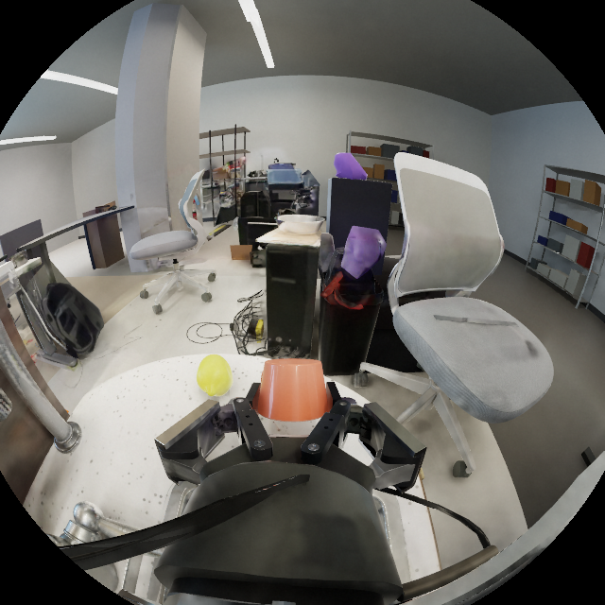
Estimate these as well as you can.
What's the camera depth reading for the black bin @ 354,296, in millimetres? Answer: Looks like 794 millimeters.
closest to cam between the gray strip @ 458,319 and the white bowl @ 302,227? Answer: Pretty sure it's the gray strip.
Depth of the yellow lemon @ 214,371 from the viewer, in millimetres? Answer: That's 223 millimeters.
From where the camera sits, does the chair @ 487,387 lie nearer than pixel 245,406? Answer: No
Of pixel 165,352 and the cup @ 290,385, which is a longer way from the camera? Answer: Farther: pixel 165,352
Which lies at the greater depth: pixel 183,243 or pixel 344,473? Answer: Pixel 183,243 is more distant.
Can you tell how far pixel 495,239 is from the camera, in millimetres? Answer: It's about 618 millimeters away.
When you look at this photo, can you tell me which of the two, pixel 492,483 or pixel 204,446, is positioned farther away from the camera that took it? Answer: It would be pixel 492,483.
